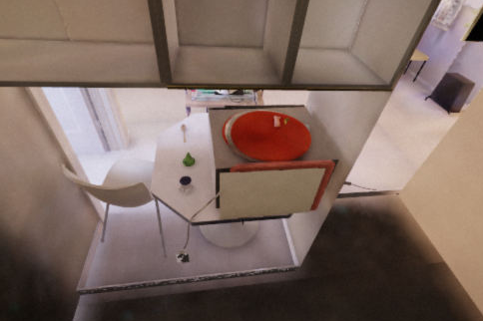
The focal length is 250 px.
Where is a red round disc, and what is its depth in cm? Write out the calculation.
Position in the image: (266, 146)
Edges: (230, 131), (311, 142)
Size in pixels = sqrt((311 - 230)^2 + (142 - 131)^2) = 82 px
Physical size ≈ 37.7 cm
Depth = focal length * physical size / size in pixels = 250 * 37.7 / 82 = 114.9 cm
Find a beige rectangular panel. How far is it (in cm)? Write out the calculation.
Position in the image: (300, 183)
Edges: (219, 196), (317, 191)
Size in pixels = sqrt((317 - 219)^2 + (196 - 191)^2) = 98 px
Physical size ≈ 44.8 cm
Depth = focal length * physical size / size in pixels = 250 * 44.8 / 98 = 114.3 cm
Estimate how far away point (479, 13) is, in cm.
128.8
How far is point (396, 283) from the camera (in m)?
1.77
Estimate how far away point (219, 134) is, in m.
1.19
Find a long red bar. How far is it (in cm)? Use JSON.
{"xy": [261, 166], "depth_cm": 102.2}
